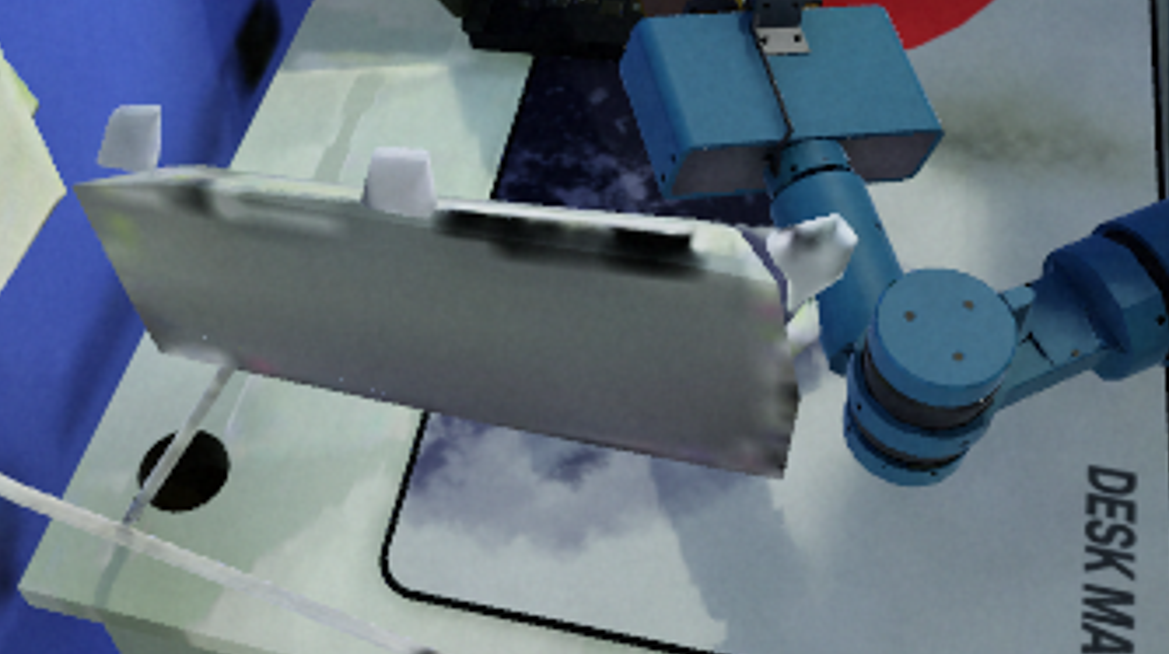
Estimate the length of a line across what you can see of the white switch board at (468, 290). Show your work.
True size: about 23.4 cm
Edges: (94, 228), (804, 346)
Size in the image = sqrt((804 - 94)^2 + (346 - 228)^2) = 720 px
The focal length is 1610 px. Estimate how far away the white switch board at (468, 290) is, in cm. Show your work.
Depth = focal length * true size / size in the image = 1610 * 23.4 / 720 = 52.3 cm
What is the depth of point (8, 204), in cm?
61.1
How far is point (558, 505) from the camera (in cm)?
87.4
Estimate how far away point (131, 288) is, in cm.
57.1
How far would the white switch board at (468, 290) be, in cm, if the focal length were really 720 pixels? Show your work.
Depth = focal length * true size / size in the image = 720 * 23.4 / 720 = 23.4 cm
